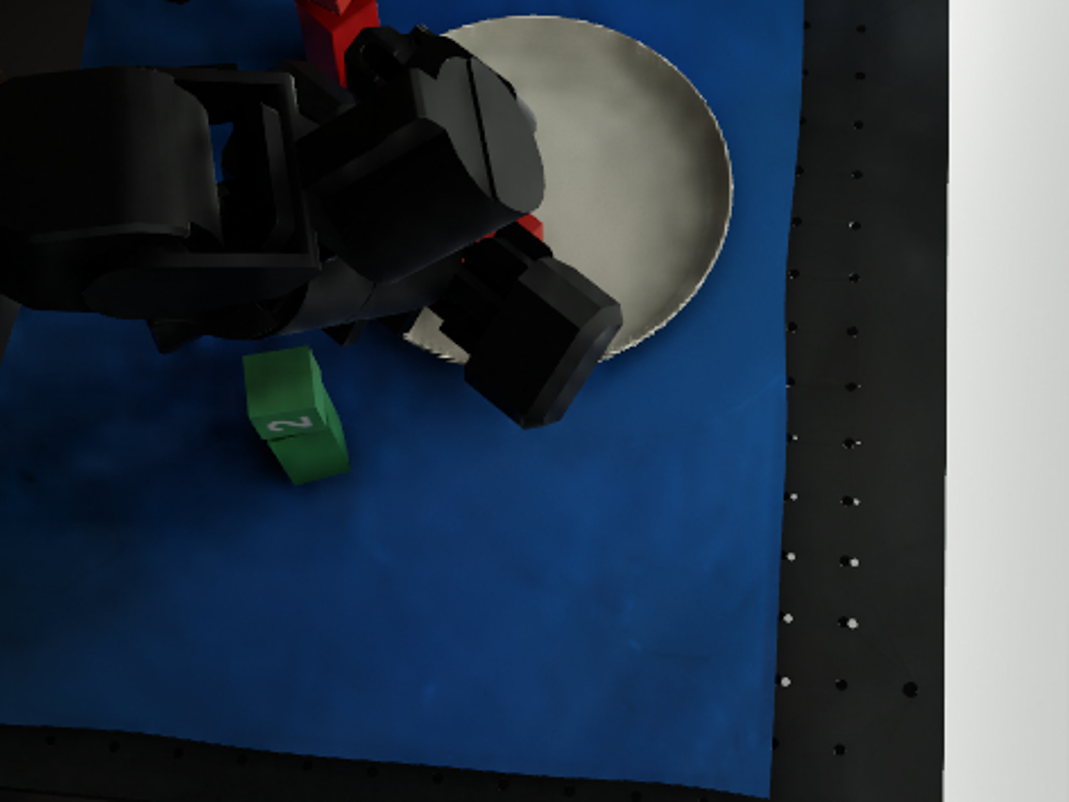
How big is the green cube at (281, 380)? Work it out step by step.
Physical size ≈ 3.7 cm
Edge pixels: (277, 351), (291, 434)
Apparent size = √((291 - 277)² + (434 - 351)²) = 84 px
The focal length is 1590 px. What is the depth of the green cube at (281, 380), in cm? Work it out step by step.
Distance from the camera = focal length · physical size / apparent size = 1590 · 3.7 / 84 = 70.0 cm
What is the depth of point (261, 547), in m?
0.74
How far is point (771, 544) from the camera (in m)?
0.73
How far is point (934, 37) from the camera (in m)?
0.83
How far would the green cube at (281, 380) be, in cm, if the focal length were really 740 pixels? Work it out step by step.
Distance from the camera = focal length · physical size / apparent size = 740 · 3.7 / 84 = 32.6 cm
